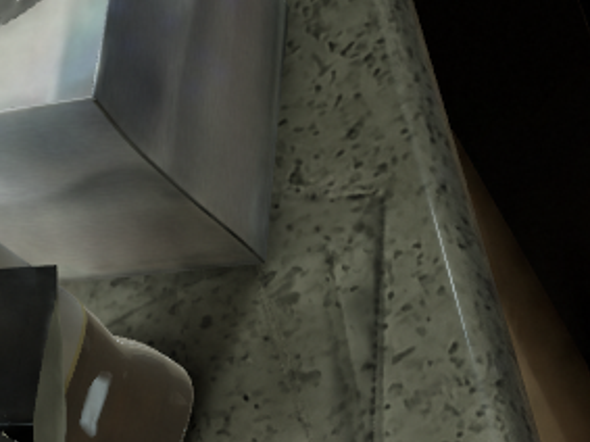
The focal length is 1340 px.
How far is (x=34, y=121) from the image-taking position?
402mm

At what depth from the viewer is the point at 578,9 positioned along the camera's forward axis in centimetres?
76.6

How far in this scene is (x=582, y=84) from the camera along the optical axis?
2.729ft

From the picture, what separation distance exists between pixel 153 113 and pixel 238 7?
0.279ft

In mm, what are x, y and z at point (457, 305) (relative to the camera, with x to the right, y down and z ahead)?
(55, 29, 462)

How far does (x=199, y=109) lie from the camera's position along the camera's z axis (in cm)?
45.6

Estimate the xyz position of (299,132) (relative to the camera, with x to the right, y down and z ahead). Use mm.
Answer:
(1, -34, 515)

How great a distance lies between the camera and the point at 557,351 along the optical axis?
39.29 inches

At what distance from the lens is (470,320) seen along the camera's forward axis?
0.459 m

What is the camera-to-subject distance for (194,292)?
50.3 cm

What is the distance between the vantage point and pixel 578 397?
1.031 m

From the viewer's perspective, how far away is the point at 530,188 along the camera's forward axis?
3.055ft

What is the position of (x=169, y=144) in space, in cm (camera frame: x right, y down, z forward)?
(-4.1, -2.5, 43.5)
